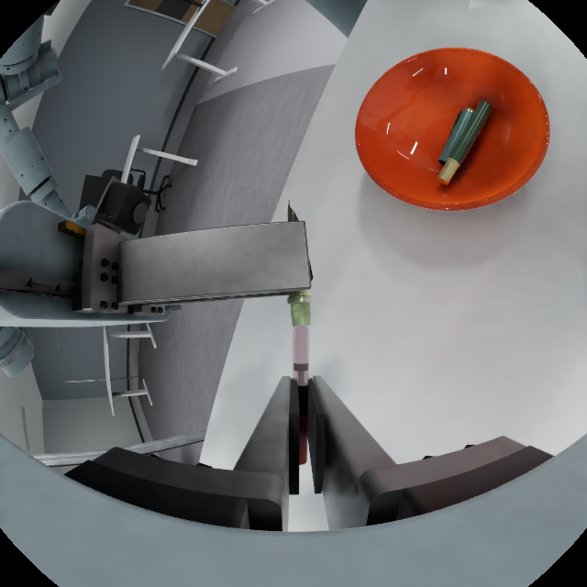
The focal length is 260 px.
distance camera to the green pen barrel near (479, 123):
13 cm
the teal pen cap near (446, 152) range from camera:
15 cm
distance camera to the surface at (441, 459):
3 cm
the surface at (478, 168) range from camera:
15 cm
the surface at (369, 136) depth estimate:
18 cm
